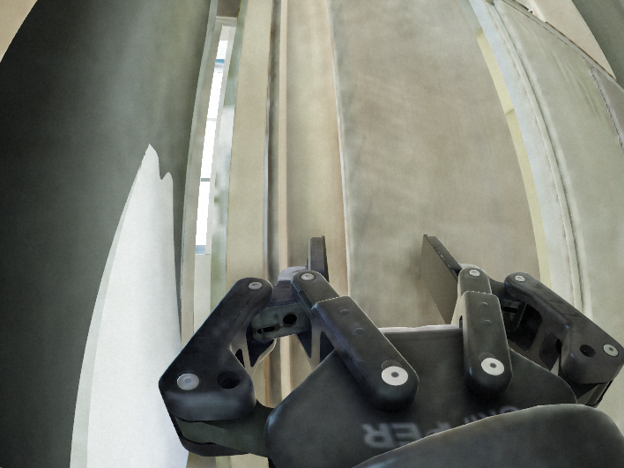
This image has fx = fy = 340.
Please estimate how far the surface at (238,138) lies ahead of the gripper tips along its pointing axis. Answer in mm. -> 16 mm or so.
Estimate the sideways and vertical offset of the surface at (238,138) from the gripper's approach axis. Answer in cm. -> Aligning the claw with the surface at (238,138) in the gripper frame takes 6.7 cm to the left and 5.4 cm up.
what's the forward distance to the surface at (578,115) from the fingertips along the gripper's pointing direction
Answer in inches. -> Looks like 7.0 in.
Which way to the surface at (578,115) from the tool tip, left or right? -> My answer: right.
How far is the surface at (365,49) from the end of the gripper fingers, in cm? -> The fingertips are 14.7 cm from the surface at (365,49).
